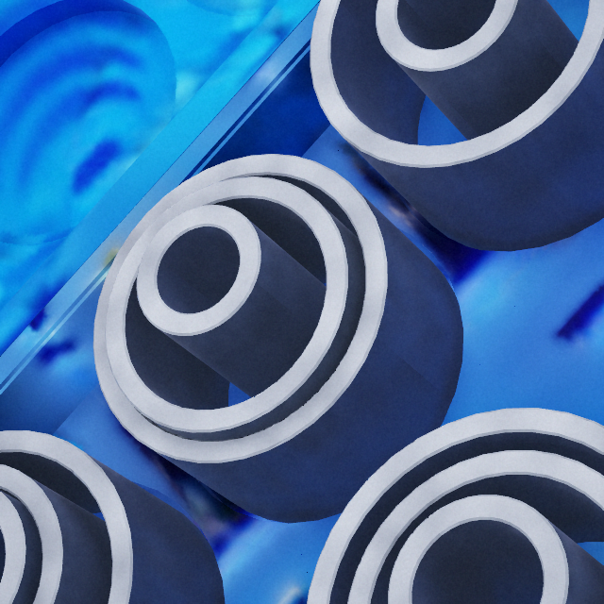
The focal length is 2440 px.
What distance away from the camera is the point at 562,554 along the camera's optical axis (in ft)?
1.625

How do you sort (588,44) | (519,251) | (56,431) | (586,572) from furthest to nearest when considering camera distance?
(56,431) > (519,251) > (588,44) > (586,572)

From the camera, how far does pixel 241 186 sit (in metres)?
0.576

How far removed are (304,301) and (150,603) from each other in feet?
0.260

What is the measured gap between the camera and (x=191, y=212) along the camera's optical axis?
572 millimetres

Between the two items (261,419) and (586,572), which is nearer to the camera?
(586,572)

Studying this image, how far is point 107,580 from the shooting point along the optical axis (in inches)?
22.54

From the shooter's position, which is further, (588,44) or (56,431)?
(56,431)

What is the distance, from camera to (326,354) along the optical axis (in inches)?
21.57

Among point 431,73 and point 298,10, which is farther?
point 298,10

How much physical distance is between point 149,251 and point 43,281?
0.175 ft

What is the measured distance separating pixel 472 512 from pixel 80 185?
0.205m

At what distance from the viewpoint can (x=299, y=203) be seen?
22.30 inches

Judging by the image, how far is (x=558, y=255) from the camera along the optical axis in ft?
1.915

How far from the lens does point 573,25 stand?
61.4 cm

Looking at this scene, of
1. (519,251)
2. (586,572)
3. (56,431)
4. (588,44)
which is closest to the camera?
(586,572)

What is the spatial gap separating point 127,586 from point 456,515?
3.40 inches

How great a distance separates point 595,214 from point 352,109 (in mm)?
64

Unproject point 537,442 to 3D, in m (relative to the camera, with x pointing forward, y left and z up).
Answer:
(0.526, -0.051, -0.030)

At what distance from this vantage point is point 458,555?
1.703ft

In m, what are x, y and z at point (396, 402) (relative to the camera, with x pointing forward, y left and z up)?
(0.565, -0.022, -0.023)

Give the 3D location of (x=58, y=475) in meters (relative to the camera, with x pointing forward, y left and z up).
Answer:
(0.597, 0.059, -0.042)

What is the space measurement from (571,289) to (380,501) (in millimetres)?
81
